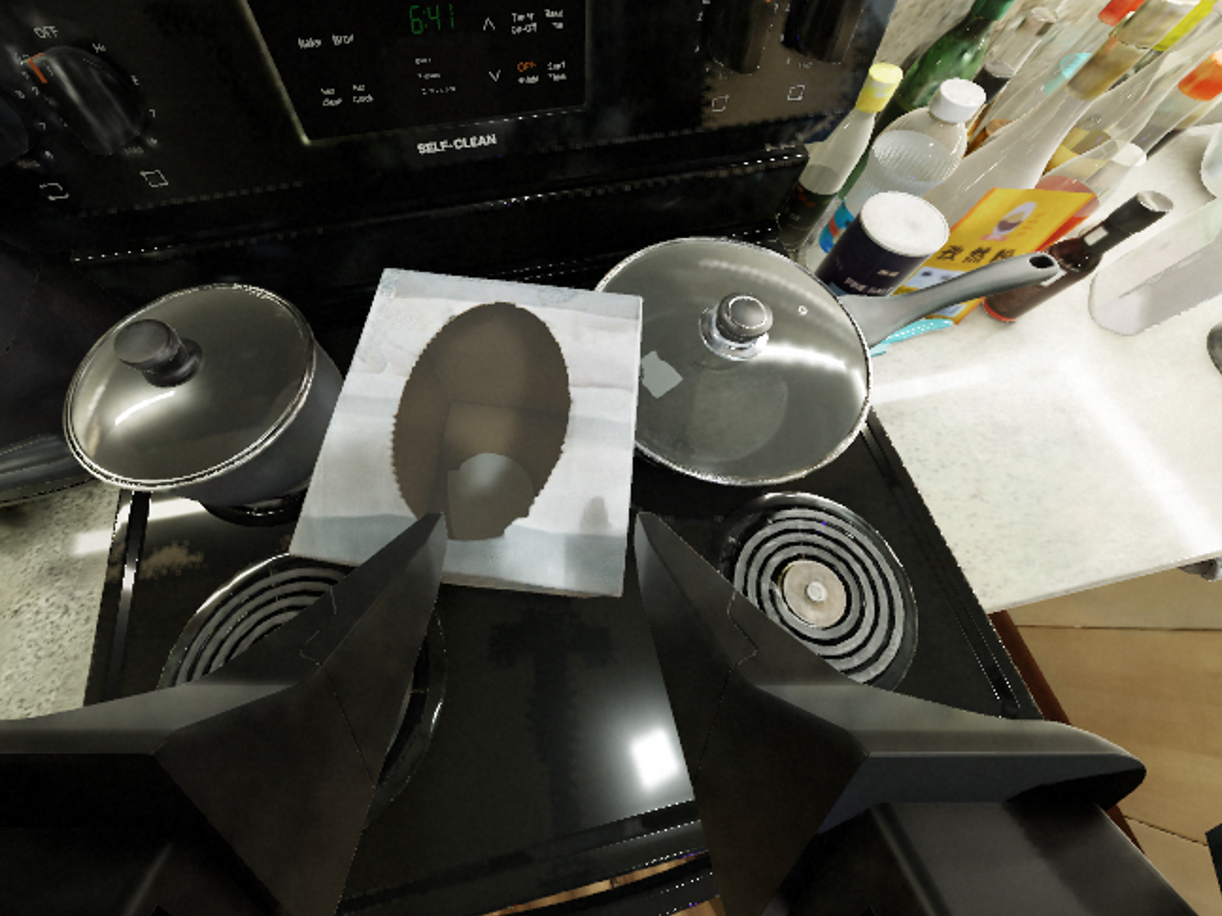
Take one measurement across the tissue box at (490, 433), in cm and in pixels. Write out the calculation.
Actual span: about 11.1 cm
Opposite edges: (332, 416), (632, 449)
Apparent span = sqrt((632 - 332)^2 + (449 - 416)^2) = 302 px
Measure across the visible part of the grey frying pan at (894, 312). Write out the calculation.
Actual span: about 18.3 cm
Opposite edges: (855, 322), (1053, 276)
Apparent span = sqrt((1053 - 855)^2 + (322 - 276)^2) = 203 px
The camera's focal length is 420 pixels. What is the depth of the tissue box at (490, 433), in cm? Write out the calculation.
Distance from the camera = focal length * actual span / apparent span = 420 * 11.1 / 302 = 15.4 cm
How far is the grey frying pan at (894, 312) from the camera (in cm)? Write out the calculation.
Distance from the camera = focal length * actual span / apparent span = 420 * 18.3 / 203 = 37.9 cm
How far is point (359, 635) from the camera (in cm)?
7.2
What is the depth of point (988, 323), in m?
0.56
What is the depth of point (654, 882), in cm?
36.0
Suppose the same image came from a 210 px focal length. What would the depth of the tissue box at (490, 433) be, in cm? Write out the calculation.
Distance from the camera = focal length * actual span / apparent span = 210 * 11.1 / 302 = 7.7 cm
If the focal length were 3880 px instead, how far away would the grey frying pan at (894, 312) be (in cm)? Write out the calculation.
Distance from the camera = focal length * actual span / apparent span = 3880 * 18.3 / 203 = 349.8 cm
